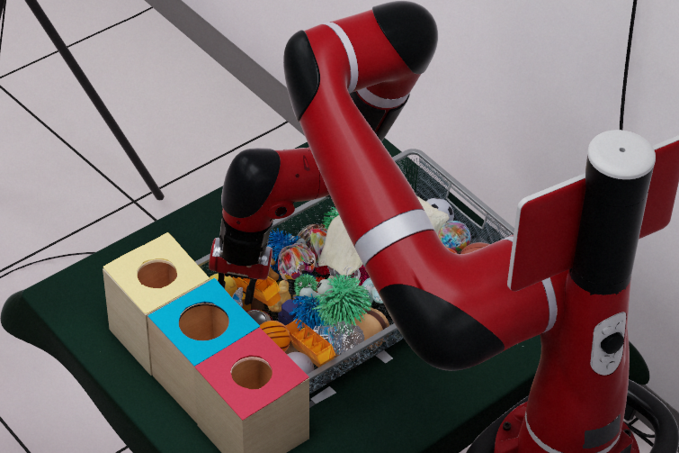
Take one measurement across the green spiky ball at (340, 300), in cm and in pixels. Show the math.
Real size ≈ 9.1 cm
Edge pixels: (317, 298), (371, 304)
Size in the image = √((371 - 317)² + (304 - 298)²) = 54 px
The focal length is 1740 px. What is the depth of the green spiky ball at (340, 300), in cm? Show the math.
Distance from the camera = focal length · real size / size in the image = 1740 · 9.1 / 54 = 293.2 cm
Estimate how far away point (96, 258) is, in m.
3.06
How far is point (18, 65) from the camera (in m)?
4.62
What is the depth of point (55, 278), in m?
3.03
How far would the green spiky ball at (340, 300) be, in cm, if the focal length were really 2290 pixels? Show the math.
Distance from the camera = focal length · real size / size in the image = 2290 · 9.1 / 54 = 385.9 cm
